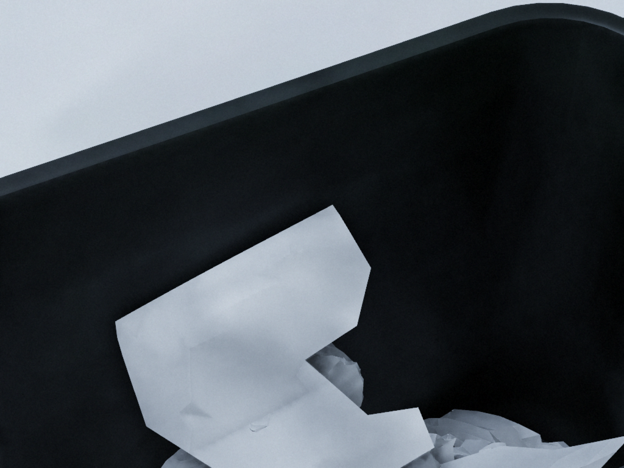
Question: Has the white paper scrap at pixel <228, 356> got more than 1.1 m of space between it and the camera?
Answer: No

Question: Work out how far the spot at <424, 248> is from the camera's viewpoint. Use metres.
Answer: The spot at <424, 248> sits about 0.605 m away.

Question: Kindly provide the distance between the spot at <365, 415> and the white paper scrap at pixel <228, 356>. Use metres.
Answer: roughly 0.035 m

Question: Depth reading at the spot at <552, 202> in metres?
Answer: The spot at <552, 202> sits about 0.605 m away.

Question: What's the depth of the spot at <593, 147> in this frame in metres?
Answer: It's roughly 0.586 m from the lens.

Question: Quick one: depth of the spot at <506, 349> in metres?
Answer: Maybe 0.650 m.

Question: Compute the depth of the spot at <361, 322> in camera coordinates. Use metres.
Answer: It's about 0.615 m away.

